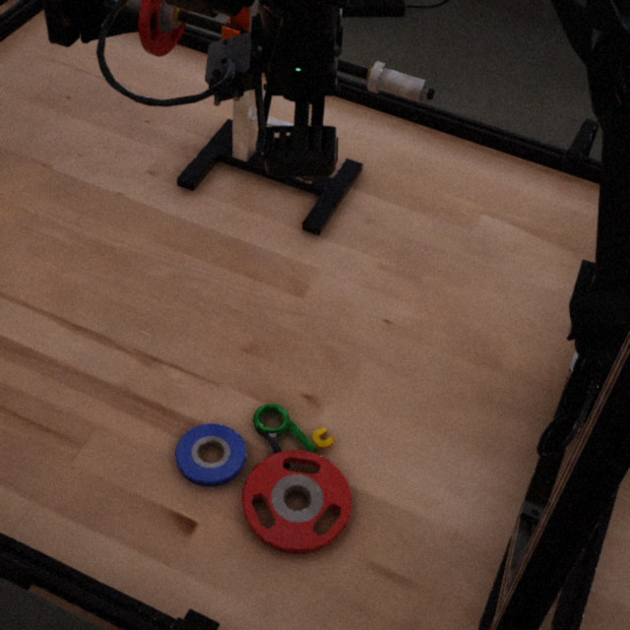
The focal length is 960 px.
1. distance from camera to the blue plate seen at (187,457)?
It's roughly 86.4cm from the lens.
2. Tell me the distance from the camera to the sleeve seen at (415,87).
94.6cm from the camera.
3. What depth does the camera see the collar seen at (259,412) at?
Somewhere near 89.7cm.
